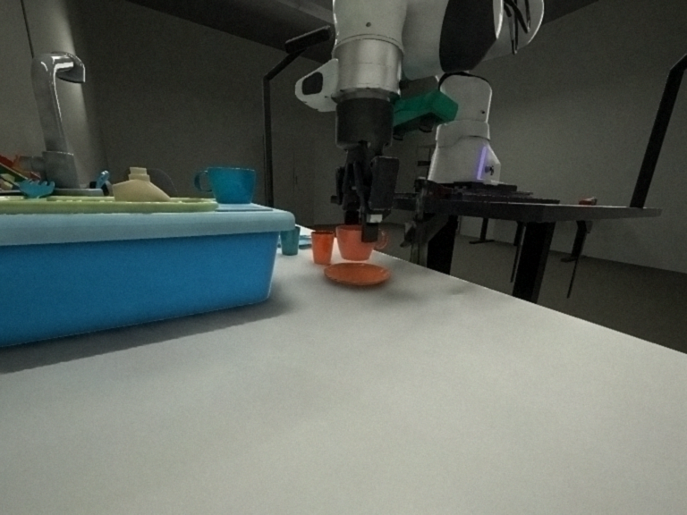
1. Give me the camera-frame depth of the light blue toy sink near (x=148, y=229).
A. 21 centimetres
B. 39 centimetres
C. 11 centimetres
A
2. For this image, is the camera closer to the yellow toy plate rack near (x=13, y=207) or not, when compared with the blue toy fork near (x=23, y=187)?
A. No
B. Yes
B
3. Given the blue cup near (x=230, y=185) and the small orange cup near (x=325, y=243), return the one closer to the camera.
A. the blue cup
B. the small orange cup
A
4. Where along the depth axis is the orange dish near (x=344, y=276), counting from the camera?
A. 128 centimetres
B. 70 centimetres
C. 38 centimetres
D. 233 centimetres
C
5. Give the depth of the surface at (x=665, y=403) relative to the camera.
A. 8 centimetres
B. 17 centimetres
B
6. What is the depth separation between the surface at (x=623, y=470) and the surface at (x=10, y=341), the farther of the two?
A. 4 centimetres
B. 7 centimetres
B
